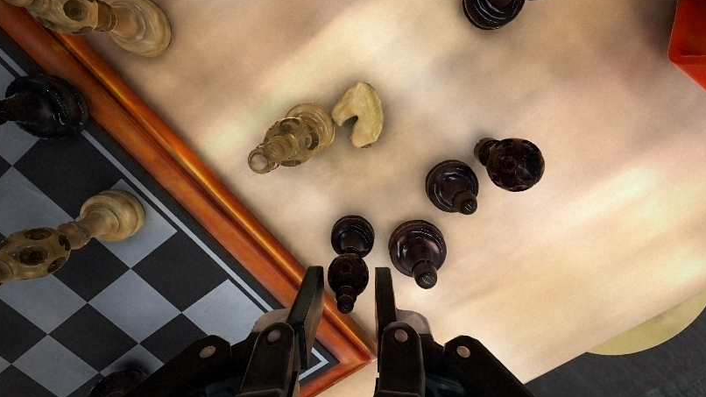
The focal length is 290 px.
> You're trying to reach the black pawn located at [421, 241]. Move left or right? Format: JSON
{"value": "right"}
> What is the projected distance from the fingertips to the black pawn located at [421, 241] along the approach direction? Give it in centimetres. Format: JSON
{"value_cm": 4}
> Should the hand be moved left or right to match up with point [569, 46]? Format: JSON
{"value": "right"}
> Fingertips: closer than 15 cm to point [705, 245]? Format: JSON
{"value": false}
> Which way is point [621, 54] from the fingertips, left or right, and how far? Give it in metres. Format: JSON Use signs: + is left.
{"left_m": -0.15}
